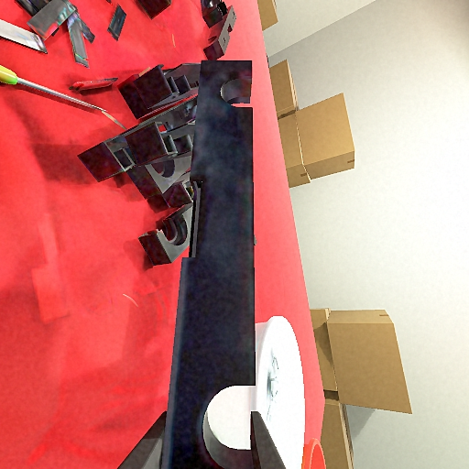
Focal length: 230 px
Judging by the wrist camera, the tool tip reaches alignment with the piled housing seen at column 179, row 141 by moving up.
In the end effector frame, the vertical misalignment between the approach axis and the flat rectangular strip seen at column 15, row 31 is 18cm up.
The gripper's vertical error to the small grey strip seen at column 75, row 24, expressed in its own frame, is 21cm up.
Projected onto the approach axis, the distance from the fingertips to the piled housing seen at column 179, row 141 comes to 12cm.
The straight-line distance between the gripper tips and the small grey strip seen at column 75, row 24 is 26cm.
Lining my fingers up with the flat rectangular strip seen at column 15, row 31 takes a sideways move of 12cm left.
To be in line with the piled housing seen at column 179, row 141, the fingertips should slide 4cm left.
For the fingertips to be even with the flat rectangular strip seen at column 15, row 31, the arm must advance 8cm.
